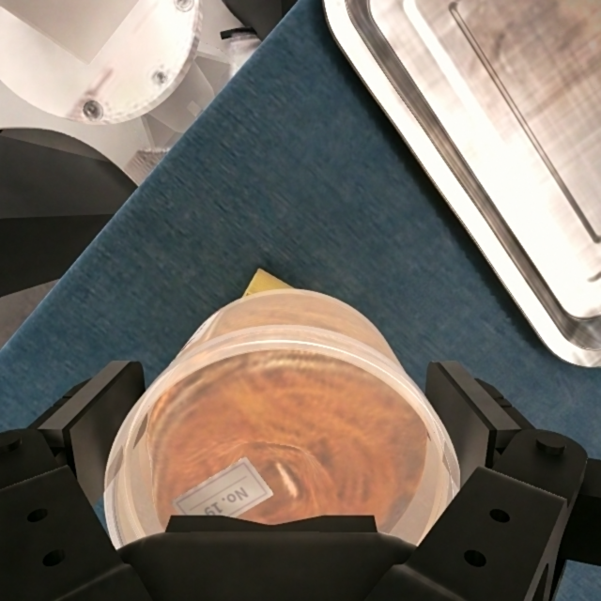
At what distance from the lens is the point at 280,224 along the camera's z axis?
0.24 metres

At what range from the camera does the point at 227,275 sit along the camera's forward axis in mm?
249

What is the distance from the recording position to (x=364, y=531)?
0.225ft

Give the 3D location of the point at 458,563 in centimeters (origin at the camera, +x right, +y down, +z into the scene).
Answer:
(1.8, 3.1, 5.4)

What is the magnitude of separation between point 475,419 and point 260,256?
0.547 ft

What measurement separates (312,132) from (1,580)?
0.723 feet

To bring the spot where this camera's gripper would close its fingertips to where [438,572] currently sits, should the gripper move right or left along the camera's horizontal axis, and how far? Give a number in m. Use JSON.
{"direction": "right", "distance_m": 0.020}

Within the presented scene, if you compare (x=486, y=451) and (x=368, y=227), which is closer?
(x=486, y=451)

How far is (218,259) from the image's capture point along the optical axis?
9.73 inches

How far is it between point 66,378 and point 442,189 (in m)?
0.22

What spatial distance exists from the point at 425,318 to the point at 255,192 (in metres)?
0.11

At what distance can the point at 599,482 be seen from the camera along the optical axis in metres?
0.08

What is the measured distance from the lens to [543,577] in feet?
0.21

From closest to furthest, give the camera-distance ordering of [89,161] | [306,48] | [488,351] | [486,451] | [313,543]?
[313,543]
[486,451]
[306,48]
[488,351]
[89,161]

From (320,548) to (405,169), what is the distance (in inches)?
8.24

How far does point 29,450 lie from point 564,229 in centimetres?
25.5

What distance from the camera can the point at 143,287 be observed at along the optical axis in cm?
24.9

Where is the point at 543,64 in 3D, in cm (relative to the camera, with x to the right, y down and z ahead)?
(11.9, -11.6, 23.0)

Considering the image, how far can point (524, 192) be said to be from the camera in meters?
0.24

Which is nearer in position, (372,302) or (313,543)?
(313,543)

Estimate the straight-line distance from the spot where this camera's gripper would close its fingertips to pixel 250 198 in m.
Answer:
0.13

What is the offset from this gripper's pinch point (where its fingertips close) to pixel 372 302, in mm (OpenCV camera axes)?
(43, -23, 117)

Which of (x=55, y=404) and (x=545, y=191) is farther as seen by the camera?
(x=545, y=191)

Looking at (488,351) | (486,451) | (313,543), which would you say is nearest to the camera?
(313,543)

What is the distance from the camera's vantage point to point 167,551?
0.06m

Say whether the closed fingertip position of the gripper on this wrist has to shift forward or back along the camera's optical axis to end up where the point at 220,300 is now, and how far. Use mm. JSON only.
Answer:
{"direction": "forward", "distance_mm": 115}

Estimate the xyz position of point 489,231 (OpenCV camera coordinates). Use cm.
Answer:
(9.3, -3.4, 22.9)
